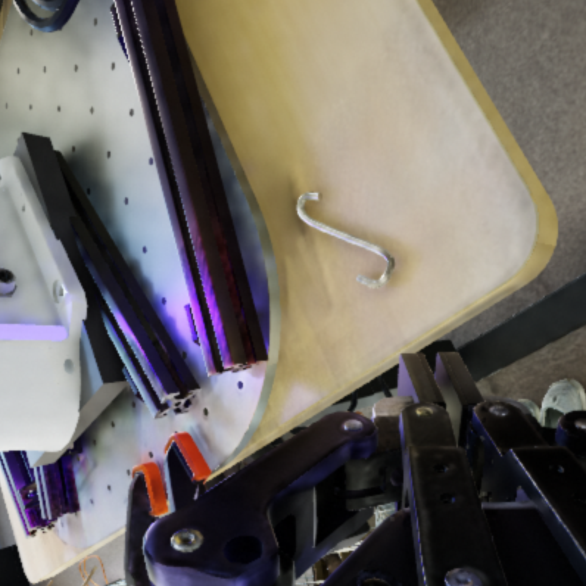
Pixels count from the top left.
Query: In terms of distance from the camera, does pixel (x=111, y=53) exceed the steel hook at (x=340, y=234)?
Result: Yes
Query: How far from pixel (x=393, y=560) is the steel hook at (x=340, y=234) in mm?
Result: Approximately 185 mm
Query: Depth estimate for pixel (x=267, y=379), please. Measure in mm.
Result: Approximately 288 mm
Query: I'd like to know the distance between pixel (x=61, y=364) and pixel (x=267, y=287). Measure in mm.
Result: Approximately 163 mm
Query: distance from camera to pixel (x=280, y=221) in mm?
Result: Approximately 289 mm
Query: At what distance from the camera does pixel (x=393, y=560) appear in mm?
Result: Approximately 81 mm
Query: Need depth of pixel (x=190, y=100) from the camera. Measure in mm.
Result: Approximately 315 mm
